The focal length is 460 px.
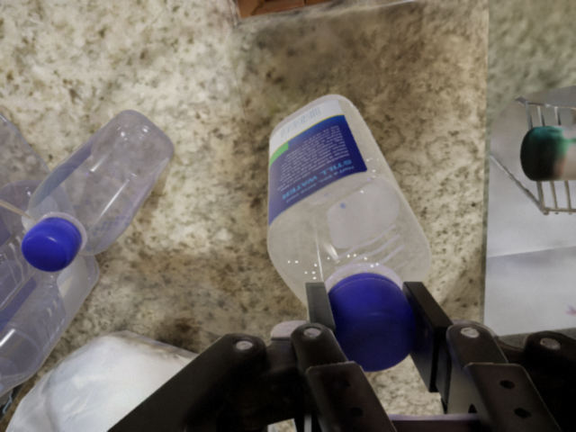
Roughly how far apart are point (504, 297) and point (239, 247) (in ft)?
1.336

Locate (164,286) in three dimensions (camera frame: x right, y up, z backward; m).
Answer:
(-0.138, -0.079, -0.511)

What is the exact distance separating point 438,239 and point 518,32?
0.665 feet

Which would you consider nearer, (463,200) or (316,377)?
(316,377)

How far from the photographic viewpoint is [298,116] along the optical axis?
274mm

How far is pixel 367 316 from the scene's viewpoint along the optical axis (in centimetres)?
14.3

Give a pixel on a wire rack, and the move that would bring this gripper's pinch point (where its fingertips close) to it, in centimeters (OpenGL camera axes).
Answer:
[555, 209], offset (25.8, 4.1, -31.9)

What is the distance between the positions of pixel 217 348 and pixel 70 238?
19.7 centimetres

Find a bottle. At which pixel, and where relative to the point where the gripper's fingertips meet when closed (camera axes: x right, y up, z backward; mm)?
[107,177], offset (-151, 60, -141)

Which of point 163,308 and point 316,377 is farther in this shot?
point 163,308

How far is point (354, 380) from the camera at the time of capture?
3.75 inches

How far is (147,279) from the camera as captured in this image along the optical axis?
0.507 m

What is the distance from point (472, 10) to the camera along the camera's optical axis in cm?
36.5

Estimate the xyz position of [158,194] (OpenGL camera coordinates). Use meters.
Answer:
(-0.128, 0.021, -0.454)

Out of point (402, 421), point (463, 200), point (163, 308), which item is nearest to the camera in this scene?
point (402, 421)

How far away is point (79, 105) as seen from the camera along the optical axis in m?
0.412

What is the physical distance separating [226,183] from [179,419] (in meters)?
0.366

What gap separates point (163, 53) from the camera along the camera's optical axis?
1.272 ft

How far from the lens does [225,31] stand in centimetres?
37.8
